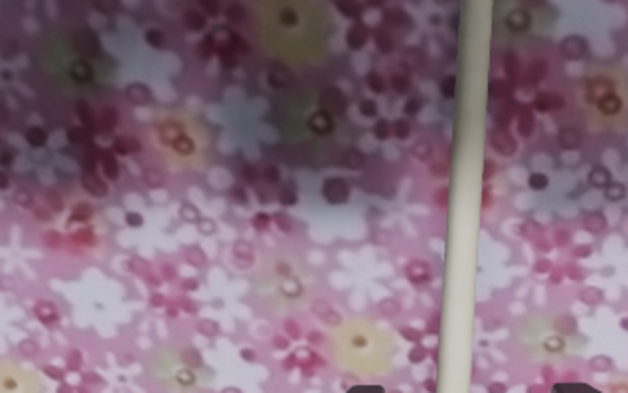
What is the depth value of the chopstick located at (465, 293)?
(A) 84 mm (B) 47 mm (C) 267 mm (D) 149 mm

(D)

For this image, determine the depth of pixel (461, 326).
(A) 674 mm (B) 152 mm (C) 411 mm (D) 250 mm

(B)

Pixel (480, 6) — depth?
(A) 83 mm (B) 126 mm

(B)

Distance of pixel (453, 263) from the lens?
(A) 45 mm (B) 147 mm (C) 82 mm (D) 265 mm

(B)

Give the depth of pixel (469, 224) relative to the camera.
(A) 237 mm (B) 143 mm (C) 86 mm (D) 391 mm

(B)

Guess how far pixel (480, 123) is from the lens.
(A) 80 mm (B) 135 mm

(B)

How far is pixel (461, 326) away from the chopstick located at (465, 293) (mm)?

7 mm

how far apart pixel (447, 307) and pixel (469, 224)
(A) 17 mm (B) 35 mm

(A)

